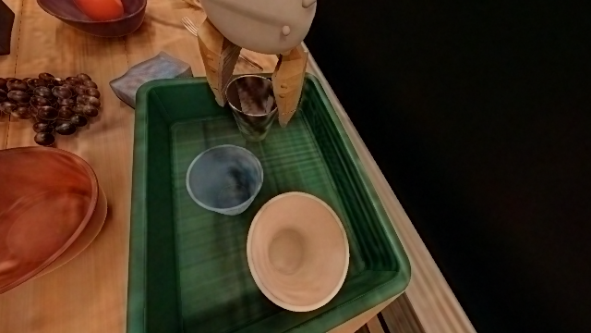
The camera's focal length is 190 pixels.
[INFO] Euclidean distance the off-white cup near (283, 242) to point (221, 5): 255 millimetres
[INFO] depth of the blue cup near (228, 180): 275 millimetres
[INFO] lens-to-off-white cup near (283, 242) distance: 261 millimetres
